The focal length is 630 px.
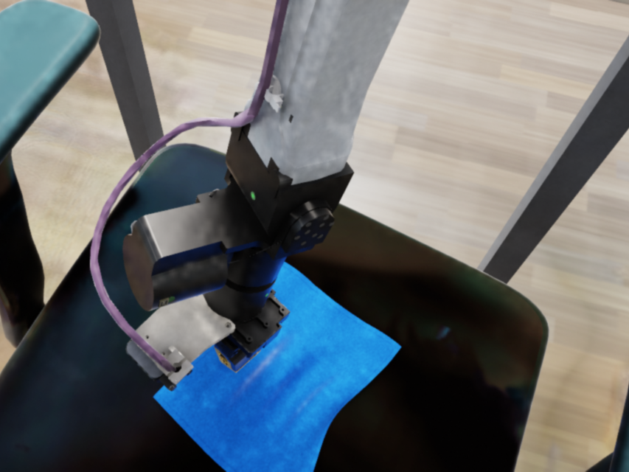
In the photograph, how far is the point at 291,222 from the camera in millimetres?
413

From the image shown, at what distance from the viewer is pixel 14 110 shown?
48.4 centimetres

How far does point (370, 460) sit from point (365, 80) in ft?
1.256

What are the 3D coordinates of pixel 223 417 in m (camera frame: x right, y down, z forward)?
(-0.087, 0.174, 0.599)

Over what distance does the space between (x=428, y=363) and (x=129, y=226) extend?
0.352 metres

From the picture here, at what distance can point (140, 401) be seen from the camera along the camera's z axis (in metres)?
0.603

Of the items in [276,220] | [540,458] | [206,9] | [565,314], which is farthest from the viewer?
[206,9]

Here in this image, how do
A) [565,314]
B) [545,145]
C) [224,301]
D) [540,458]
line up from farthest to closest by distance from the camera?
1. [545,145]
2. [565,314]
3. [540,458]
4. [224,301]

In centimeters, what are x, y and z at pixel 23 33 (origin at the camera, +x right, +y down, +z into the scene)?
(-24.7, -17.2, 52.2)

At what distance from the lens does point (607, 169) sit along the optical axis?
1486 millimetres

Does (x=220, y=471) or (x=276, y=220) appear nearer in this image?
(x=276, y=220)

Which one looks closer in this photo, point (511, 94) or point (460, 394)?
point (460, 394)

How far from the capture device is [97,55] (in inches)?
61.64

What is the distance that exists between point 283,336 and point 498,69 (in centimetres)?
122.4

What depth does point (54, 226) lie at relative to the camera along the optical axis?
1.322m

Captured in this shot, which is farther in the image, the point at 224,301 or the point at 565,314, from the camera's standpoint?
the point at 565,314

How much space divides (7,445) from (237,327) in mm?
254

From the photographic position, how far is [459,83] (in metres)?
1.591

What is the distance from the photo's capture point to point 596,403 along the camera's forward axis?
1212mm

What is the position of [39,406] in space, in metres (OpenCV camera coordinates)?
(-0.264, 0.164, 0.592)

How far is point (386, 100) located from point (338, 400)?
1.068 meters

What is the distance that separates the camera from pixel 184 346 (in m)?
0.509

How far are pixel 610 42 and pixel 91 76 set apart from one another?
1355 mm
